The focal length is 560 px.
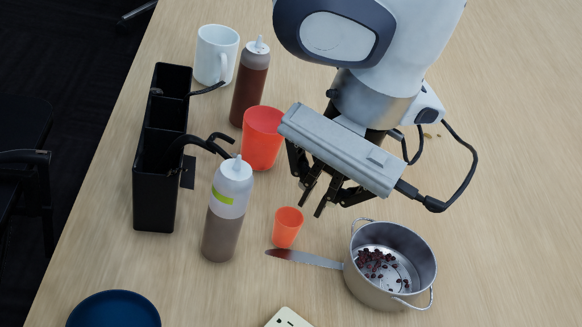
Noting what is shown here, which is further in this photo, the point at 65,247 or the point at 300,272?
the point at 300,272

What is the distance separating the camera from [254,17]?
4.256 feet

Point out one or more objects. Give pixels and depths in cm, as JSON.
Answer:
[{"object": "squeeze bottle", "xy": [221, 212], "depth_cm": 68.4}, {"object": "white cup", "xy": [218, 46], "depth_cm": 98.9}, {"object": "small orange cup", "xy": [285, 217], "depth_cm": 79.6}, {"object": "silver knife", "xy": [311, 259], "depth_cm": 78.9}, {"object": "silver pot", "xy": [419, 263], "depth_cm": 79.6}]

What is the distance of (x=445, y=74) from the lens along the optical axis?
4.269ft

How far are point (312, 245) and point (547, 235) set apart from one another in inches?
16.67

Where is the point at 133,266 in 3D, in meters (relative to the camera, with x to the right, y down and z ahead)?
(-0.200, 0.131, 0.716)

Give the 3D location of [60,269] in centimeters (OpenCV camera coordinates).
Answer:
(-28.2, 13.0, 68.8)

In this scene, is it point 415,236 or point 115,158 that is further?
point 115,158

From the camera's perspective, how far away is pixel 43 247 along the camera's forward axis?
1580 mm

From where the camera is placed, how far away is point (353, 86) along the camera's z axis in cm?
57.3

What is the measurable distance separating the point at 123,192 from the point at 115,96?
4.763 feet

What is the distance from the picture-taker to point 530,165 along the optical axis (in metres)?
1.10

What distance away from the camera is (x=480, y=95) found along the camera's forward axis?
1.26 metres

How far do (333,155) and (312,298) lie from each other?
263mm

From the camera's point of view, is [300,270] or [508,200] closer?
[300,270]

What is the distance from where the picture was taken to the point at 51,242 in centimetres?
89.3

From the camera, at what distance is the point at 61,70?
2204 mm

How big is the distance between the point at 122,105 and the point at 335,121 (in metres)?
0.49
